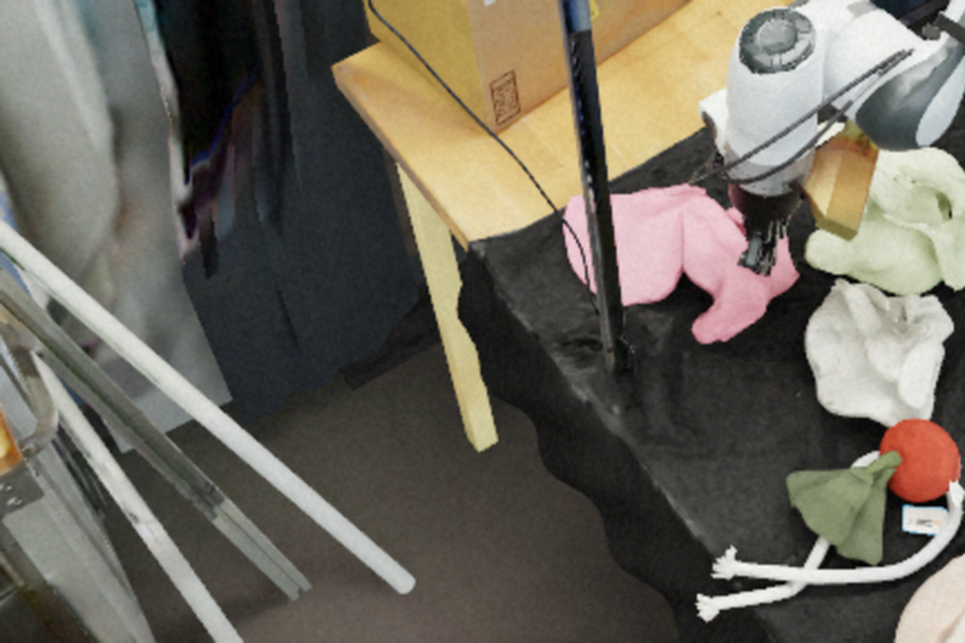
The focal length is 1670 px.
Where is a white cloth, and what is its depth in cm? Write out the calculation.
Location: (896, 340)
Edge pixels: (806, 335), (940, 369)
Size in pixels = sqrt((940 - 806)**2 + (369 - 335)**2) = 138 px
Physical size ~ 14.8 cm
Distance from the camera = focal length * physical size / size in pixels = 1670 * 14.8 / 138 = 179.1 cm
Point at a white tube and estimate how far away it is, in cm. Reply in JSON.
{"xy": [61, 396], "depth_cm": 239.4}
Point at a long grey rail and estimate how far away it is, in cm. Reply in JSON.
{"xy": [21, 320], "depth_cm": 185.5}
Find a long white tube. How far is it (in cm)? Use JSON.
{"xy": [190, 396], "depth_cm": 234.8}
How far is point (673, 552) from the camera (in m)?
1.81
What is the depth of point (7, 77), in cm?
223.9
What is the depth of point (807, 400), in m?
1.79
